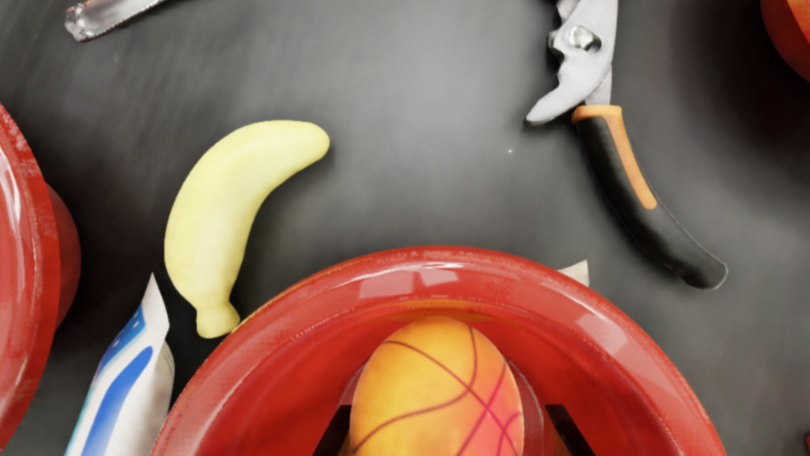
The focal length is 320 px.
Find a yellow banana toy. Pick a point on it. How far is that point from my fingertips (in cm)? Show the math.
Where the fingertips would meet: at (450, 421), depth ≈ 11.9 cm
Yellow banana toy: at (209, 189), depth ≈ 11.5 cm
Ahead = object depth - fingertip depth = 11.5 - 11.9 = -0.4 cm
Right of the fingertips ≈ -8.6 cm
Down from the fingertips ≈ -8.6 cm
Distance = √(ahead² + right² + down²) = √((-0.4)² + (-8.6)² + (-8.6)²) = 12.2 cm
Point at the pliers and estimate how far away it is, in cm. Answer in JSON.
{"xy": [584, 78], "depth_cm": 13.4}
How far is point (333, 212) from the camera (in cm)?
14.5
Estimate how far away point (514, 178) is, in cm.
14.6
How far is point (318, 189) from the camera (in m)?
0.146
